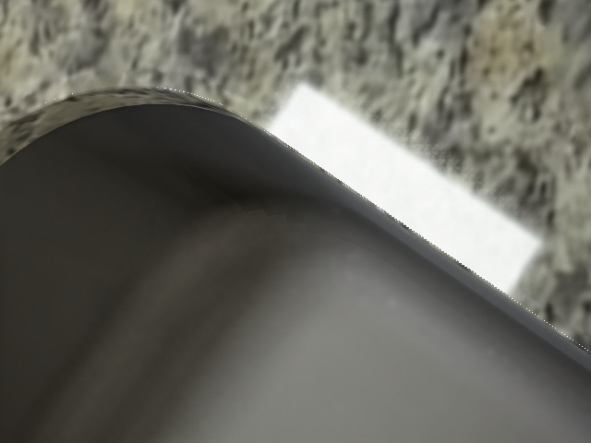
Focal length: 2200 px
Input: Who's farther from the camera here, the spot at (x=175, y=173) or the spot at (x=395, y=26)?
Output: The spot at (x=175, y=173)
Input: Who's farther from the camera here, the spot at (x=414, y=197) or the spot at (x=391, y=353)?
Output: The spot at (x=391, y=353)
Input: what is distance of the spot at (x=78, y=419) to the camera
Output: 86.6 cm
